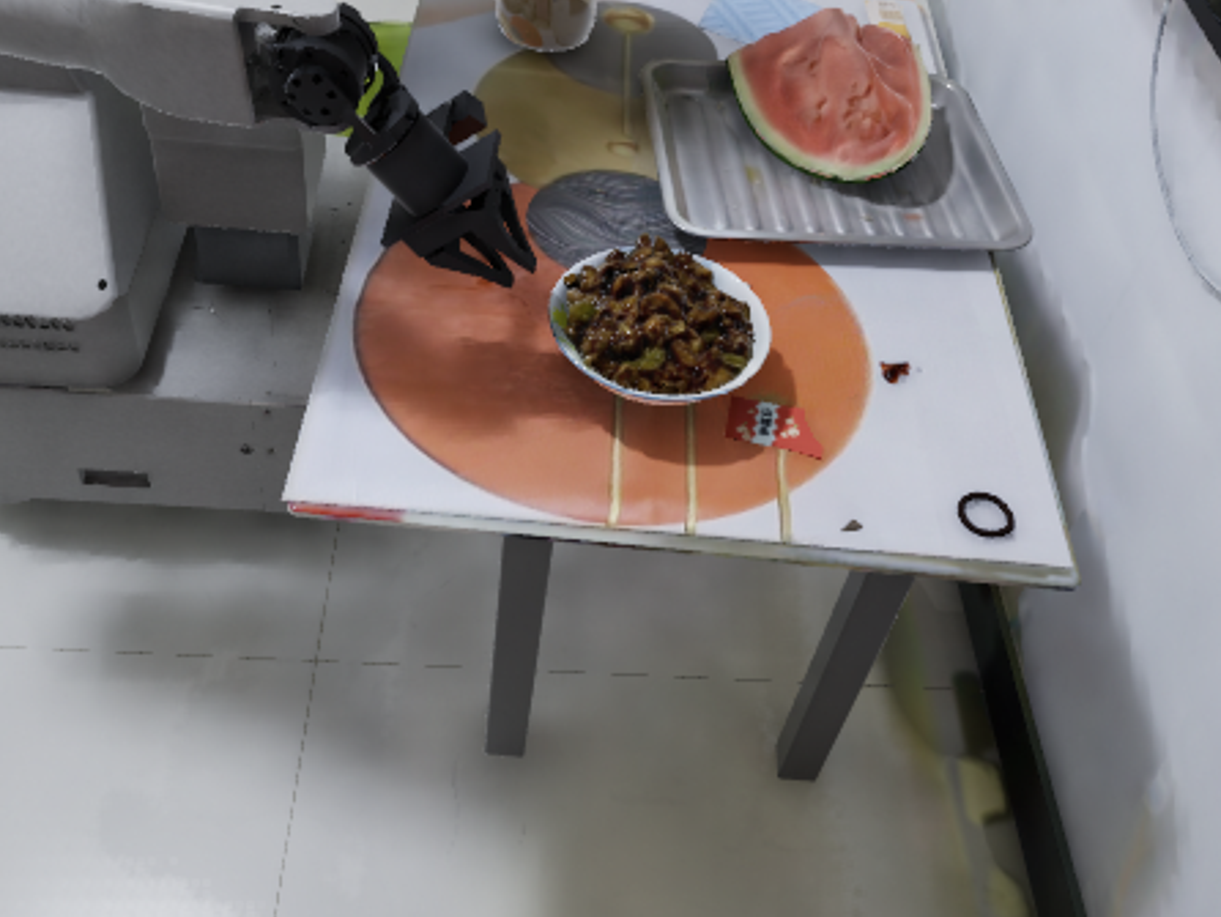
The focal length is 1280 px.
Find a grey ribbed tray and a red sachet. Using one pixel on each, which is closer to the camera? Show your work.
Grey ribbed tray: pixel (973, 201), depth ≈ 128.9 cm
Red sachet: pixel (789, 428), depth ≈ 103.7 cm
Comparison: 103.7 < 128.9
Closer to the camera: red sachet
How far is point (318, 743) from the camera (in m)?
1.389
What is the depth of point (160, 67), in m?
0.871
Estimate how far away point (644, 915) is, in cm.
130.7
